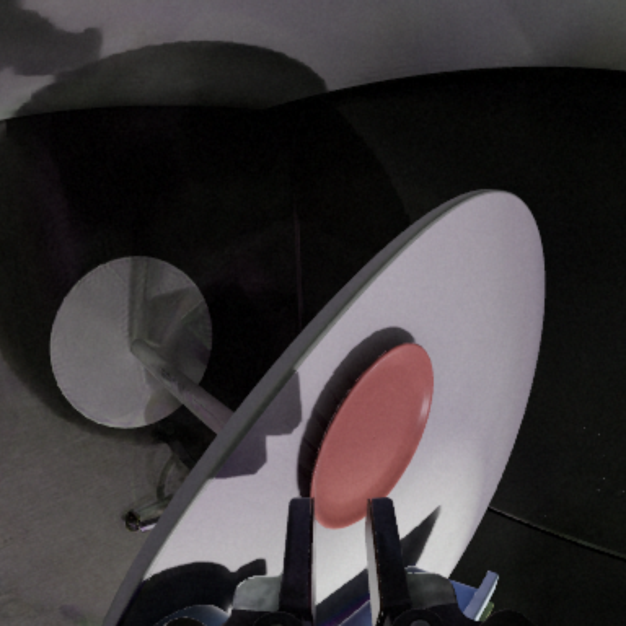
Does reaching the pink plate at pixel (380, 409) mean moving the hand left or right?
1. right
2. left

1

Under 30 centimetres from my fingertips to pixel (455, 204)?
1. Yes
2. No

1

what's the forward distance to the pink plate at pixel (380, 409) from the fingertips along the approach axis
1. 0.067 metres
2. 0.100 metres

1

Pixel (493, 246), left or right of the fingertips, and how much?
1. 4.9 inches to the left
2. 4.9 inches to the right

2

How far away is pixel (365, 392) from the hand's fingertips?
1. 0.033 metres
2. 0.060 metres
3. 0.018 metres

2

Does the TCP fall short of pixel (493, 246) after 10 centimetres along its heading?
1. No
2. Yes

2

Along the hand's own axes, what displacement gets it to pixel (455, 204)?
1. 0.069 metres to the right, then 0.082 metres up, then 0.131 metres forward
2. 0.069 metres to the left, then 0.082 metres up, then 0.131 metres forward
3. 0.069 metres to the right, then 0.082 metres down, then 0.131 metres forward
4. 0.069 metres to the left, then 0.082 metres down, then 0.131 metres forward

1

